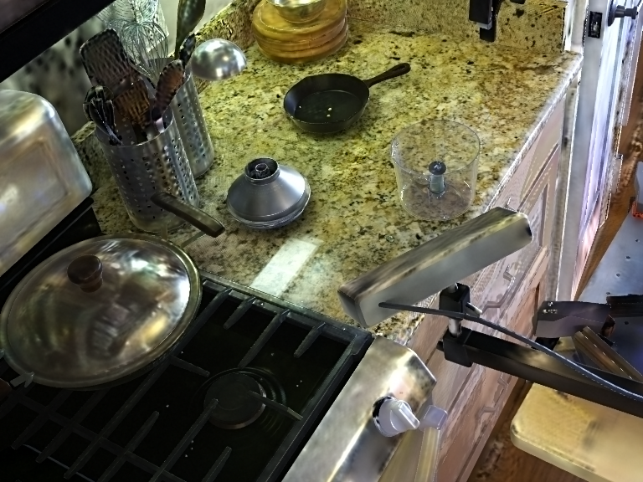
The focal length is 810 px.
- From the camera's point of view, how much farther is the transparent container located at (434,196) than the stove grate located at (270,473)? I need it in m. Return JSON.
- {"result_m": 0.25}
- From the camera's point of view, how much farther is the brown plate located at (311,51) than the pan lid located at (87,315)? I need it in m. Return JSON.
- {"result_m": 0.57}
- From the camera's point of view, how much farther is the small black frying pan located at (325,113) than the silver ladle located at (203,64)? I need it in m. Return JSON.
- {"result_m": 0.25}
- From the camera's point of view, how much farther is pixel (394,182) than pixel (218,405)? I need it in m. Return JSON.
- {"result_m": 0.27}
- From the camera's point of view, how much farther is pixel (633,171) than pixel (352,165)? I need it in m. Return JSON.
- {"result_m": 1.22}
